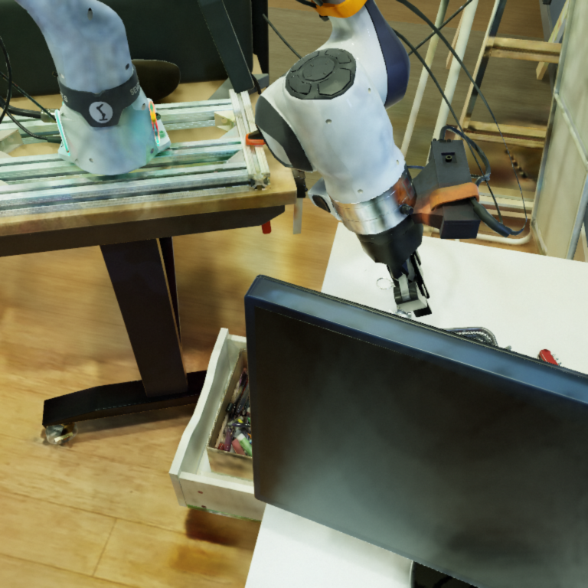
what's the gap in depth from the point at (486, 330) to the point at (118, 329)
Measure in cm. Tell me briefly.

The gap is 106.0 centimetres.

At what distance from the camera does the point at (1, 400) appear? Measure in cm. Tell me briefly.

The depth is 165.0 centimetres.

need distance the point at (348, 9) to the point at (381, 418)
Measure in cm. Tell me briefly.

I get 40.7 centimetres.

What depth would a depth sensor at the camera report for the point at (348, 9)? Measure in cm. Tell me briefly.

Roughly 59.4 centimetres.

What's the depth of the point at (554, 566) in this frame? Measure in cm. Tell me briefly.

Approximately 48.7 centimetres.

